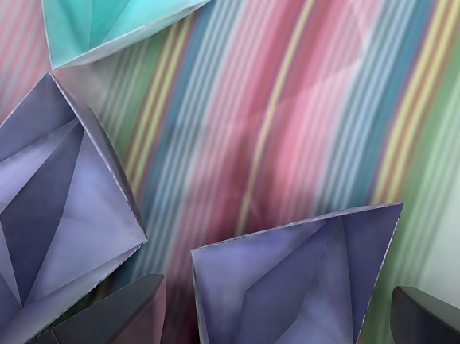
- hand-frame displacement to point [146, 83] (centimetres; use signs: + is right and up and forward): [-3.3, 4.9, 2.3]
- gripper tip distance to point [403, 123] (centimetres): 5.5
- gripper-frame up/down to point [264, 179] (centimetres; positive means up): 2.4
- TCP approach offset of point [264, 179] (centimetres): 1.7
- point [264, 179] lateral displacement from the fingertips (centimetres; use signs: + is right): -0.2
